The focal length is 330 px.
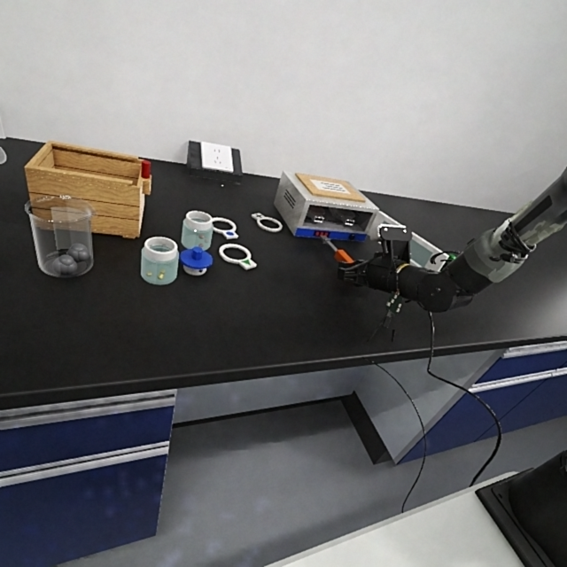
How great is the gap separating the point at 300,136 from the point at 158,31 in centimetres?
44.8

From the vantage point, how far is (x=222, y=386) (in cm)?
102.8

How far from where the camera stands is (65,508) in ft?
1.913

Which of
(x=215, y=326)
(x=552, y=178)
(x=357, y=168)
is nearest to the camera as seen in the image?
(x=215, y=326)

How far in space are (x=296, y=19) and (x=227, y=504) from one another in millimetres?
1350

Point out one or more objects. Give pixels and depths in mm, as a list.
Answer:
- jar [155,271]: 507 mm
- cupboard door [523,412]: 1247 mm
- board [332,190]: 802 mm
- transparent glass beaker [53,229]: 430 mm

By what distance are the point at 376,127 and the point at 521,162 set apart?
0.773 m

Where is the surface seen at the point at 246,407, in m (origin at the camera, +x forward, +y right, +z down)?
(1.152, -0.127, 0.426)

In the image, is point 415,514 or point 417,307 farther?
point 417,307

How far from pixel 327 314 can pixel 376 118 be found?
789mm

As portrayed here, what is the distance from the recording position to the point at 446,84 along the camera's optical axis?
1075 millimetres

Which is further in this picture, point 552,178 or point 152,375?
point 552,178

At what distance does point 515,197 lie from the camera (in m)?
1.538

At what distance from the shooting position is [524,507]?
0.364 meters

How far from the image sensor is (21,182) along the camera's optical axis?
2.144 feet

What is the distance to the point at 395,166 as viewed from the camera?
121.0 centimetres

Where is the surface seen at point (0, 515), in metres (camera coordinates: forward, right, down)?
(0.529, -0.448, 0.367)

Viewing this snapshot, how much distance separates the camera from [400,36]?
3.079ft
